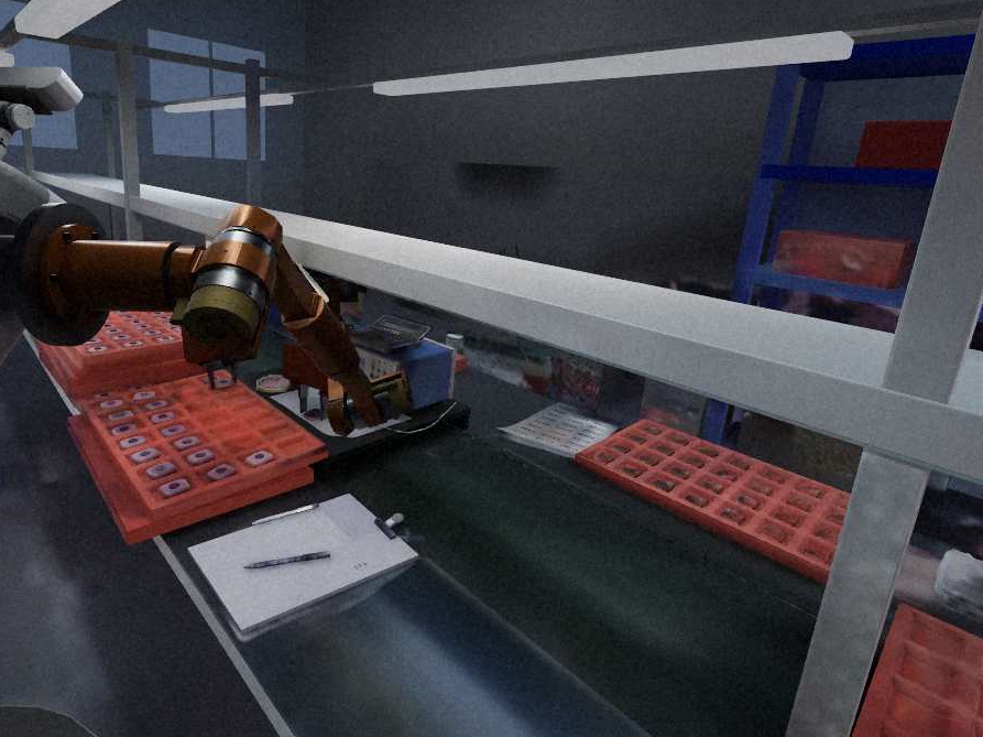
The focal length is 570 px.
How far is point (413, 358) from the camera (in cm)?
129.9
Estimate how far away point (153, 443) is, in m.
1.113
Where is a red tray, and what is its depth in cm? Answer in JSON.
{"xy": [760, 516], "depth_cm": 108.2}
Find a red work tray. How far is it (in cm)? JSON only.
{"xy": [233, 419], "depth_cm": 122.0}
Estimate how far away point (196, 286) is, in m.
0.606
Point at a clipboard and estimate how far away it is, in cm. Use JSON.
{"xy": [259, 603], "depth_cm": 80.8}
